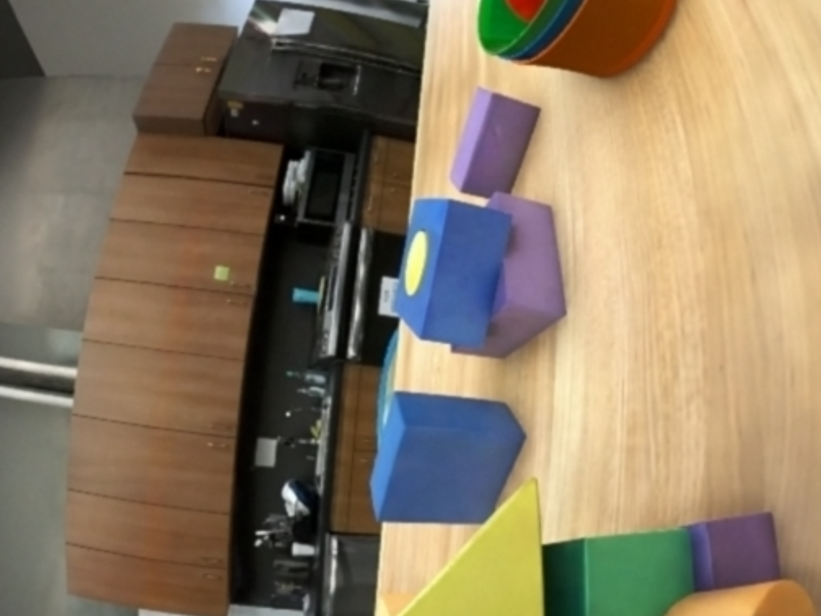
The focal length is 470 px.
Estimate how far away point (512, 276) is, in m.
0.239
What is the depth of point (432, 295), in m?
0.239
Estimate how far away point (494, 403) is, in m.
0.293
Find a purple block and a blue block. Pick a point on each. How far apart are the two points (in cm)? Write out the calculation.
Purple block: pixel (531, 292), depth: about 23.9 cm
Blue block: pixel (474, 238), depth: about 23.3 cm
Gap across the image: about 4.1 cm
Depth gap = 23.9 - 23.3 = 0.6 cm
Distance = sqrt(gap across the image^2 + depth gap^2) = sqrt(4.1^2 + 0.6^2) = 4.1 cm
